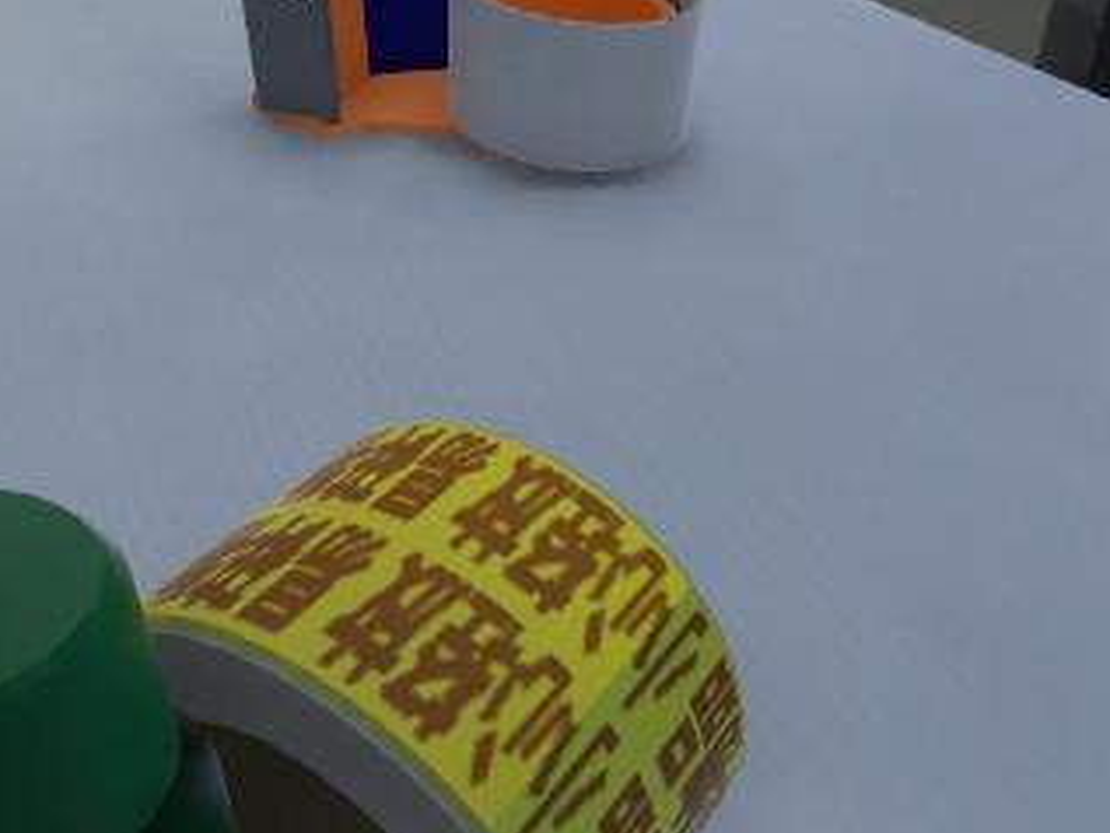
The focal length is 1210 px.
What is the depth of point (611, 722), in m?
0.144
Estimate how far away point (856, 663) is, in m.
0.244
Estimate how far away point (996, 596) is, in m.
0.262
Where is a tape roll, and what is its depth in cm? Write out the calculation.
Position in the image: (519, 61)
Opposite edges: (448, 54), (696, 54)
Span in pixels = 696 - 448 = 248 px
Physical span: about 8.0 cm
Depth = focal length * physical span / span in pixels = 1210 * 8.0 / 248 = 39.0 cm
